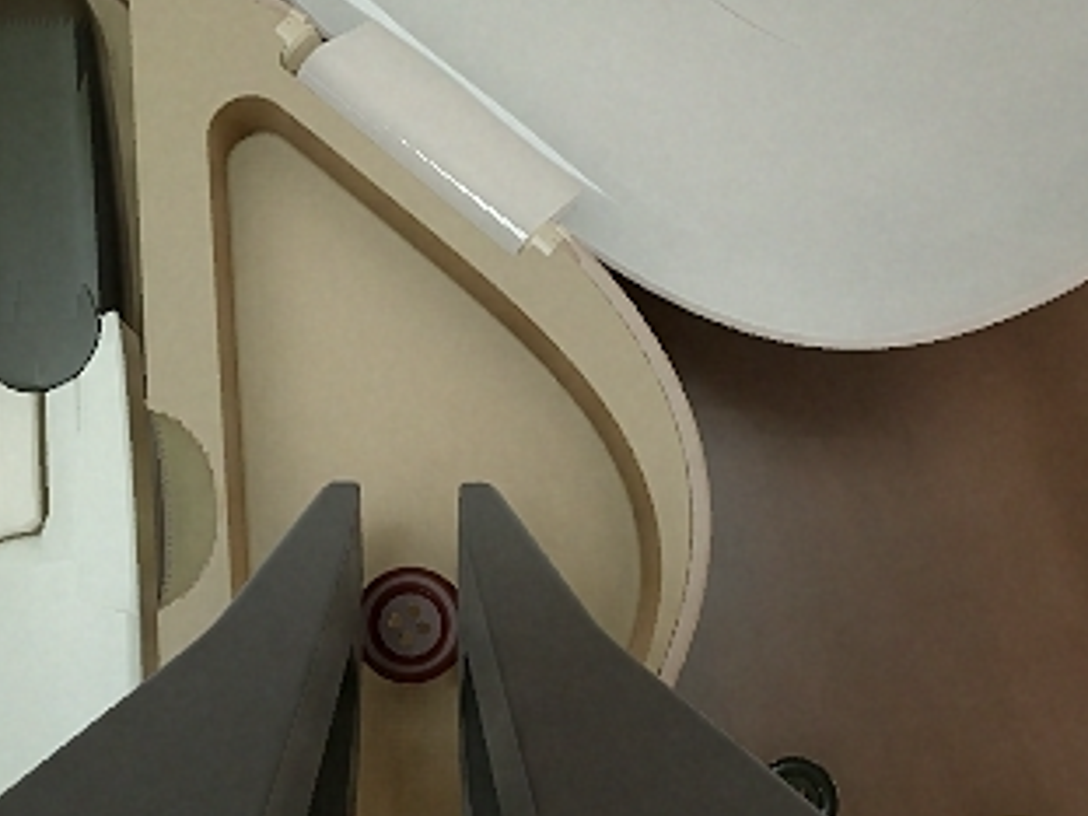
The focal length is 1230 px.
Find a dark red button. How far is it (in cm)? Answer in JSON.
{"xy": [435, 656], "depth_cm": 11.6}
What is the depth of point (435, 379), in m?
0.14
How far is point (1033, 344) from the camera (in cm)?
17.0
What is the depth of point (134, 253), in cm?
13.6
